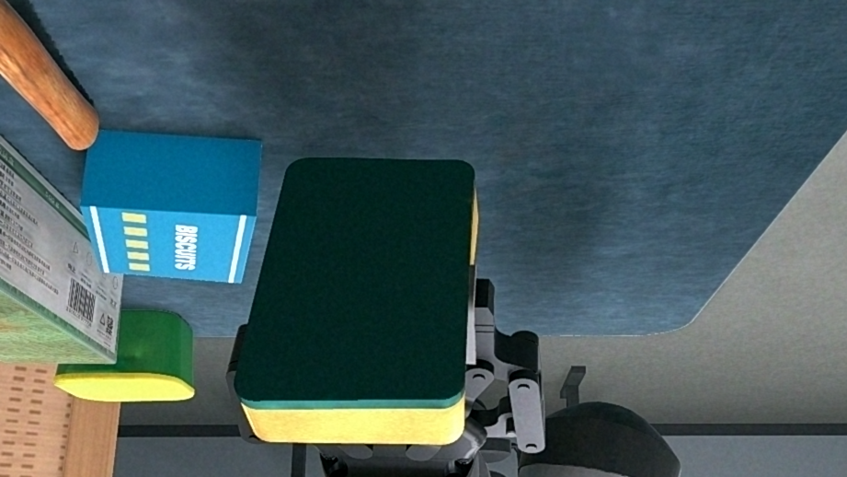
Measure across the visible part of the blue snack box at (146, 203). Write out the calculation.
True span ≈ 10.5 cm
Edge pixels: (80, 199), (256, 212)
Span in the image = √((256 − 80)² + (212 − 199)²) = 176 px
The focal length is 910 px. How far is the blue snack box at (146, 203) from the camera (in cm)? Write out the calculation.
Depth = focal length × true span / span in the image = 910 × 10.5 / 176 = 54.3 cm
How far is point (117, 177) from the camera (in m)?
0.565
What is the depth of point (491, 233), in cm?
74.7
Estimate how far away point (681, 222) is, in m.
0.725
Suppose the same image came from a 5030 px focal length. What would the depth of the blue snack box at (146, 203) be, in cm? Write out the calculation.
Depth = focal length × true span / span in the image = 5030 × 10.5 / 176 = 300.1 cm
